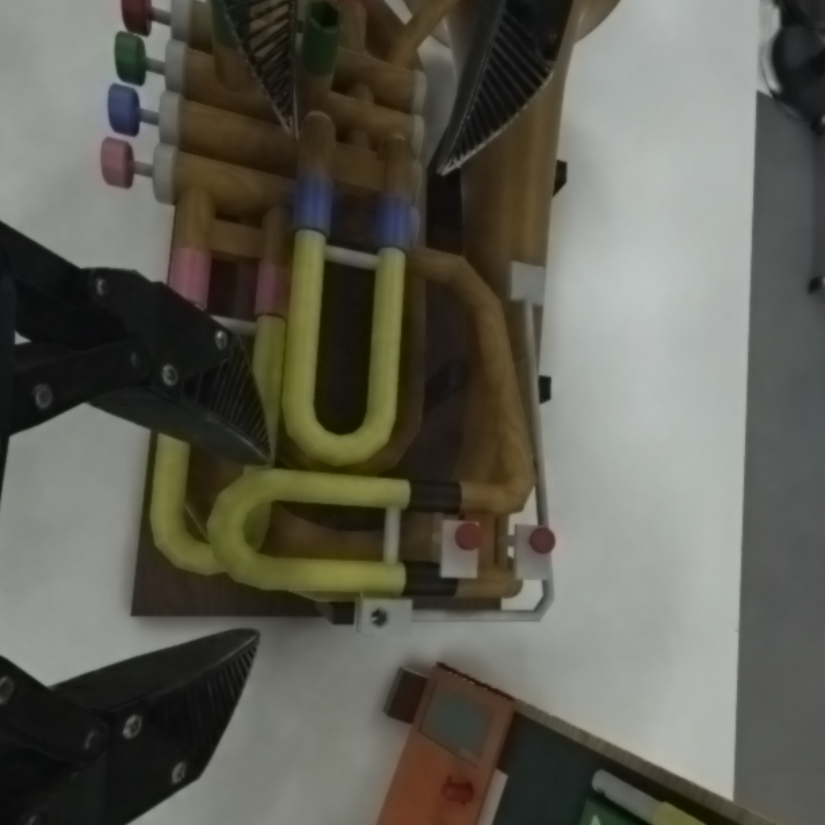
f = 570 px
Prompt: Which one's closer to the fingers, the yellow u-shaped tube seen at column 333, row 489 or the orange panel seen at column 451, row 737?
Response: the yellow u-shaped tube

Prompt: How far must you still advance to be level with the surface at column 562, row 679?
Response: approx. 24.6cm

Prompt: In the left-right direction, how far is the surface at column 562, row 679 from the fingers?
Response: 11.6cm to the right

